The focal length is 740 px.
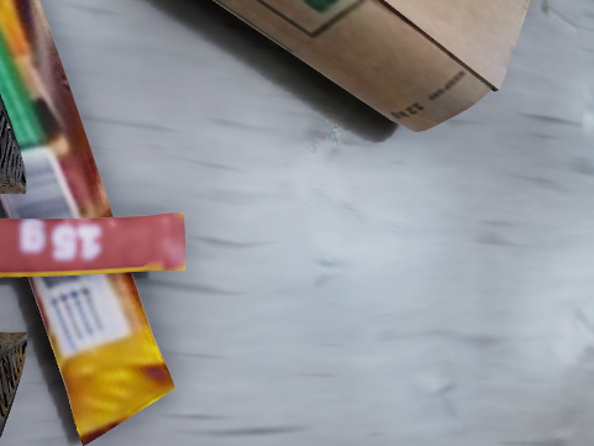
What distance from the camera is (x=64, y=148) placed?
233 mm

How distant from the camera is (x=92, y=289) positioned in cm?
23.5

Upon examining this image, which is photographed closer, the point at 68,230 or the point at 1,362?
the point at 1,362

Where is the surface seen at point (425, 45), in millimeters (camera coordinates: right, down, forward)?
(42, -58, 241)

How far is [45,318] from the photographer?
23.2 centimetres

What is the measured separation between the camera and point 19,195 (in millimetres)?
228

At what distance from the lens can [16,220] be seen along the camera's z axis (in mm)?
221

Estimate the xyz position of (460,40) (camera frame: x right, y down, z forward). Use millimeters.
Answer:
(54, -60, 243)

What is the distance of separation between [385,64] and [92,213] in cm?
10.9

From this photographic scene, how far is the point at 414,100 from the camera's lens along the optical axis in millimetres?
262

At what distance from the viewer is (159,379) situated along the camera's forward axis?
9.85 inches

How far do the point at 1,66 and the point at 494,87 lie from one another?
159mm

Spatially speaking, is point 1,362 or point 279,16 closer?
point 1,362

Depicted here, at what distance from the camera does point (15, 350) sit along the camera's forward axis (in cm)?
17.8

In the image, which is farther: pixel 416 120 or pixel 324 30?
pixel 416 120

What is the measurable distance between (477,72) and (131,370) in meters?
0.151

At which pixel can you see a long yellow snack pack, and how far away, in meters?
(16, 253), 0.218 meters
